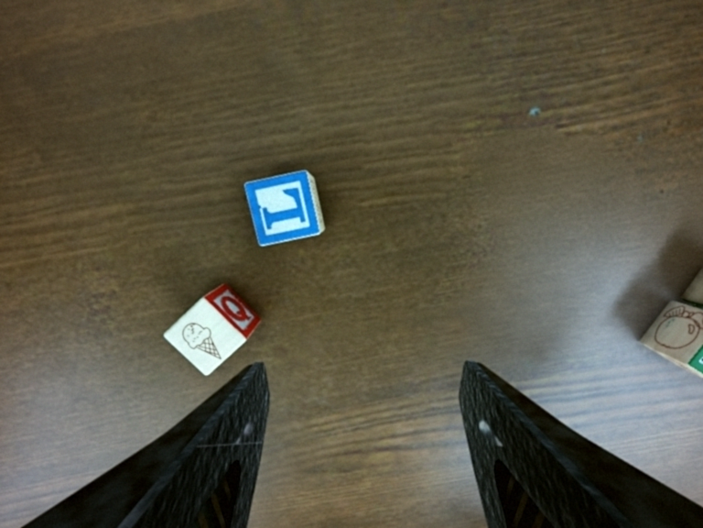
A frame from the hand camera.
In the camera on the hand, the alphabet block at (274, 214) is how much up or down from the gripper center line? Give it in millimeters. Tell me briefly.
23 millimeters up.
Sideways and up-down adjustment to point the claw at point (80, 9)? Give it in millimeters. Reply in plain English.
141 millimeters to the left and 110 millimeters up to line up with point (80, 9).
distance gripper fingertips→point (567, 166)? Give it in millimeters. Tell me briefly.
My estimate: 169 millimeters.
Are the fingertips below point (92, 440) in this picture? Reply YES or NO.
NO.
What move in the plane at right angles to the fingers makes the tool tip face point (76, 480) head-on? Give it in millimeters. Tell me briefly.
Slide 179 millimeters to the left and 147 millimeters down.
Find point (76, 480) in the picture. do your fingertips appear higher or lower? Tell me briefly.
The fingertips are higher in the picture.
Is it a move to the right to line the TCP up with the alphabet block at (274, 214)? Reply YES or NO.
NO
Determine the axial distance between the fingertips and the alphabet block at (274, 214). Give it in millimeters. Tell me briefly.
80 millimeters forward.
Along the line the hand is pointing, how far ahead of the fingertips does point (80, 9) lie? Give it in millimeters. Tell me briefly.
136 millimeters more.
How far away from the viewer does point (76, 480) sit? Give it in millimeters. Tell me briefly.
217 millimeters or so.
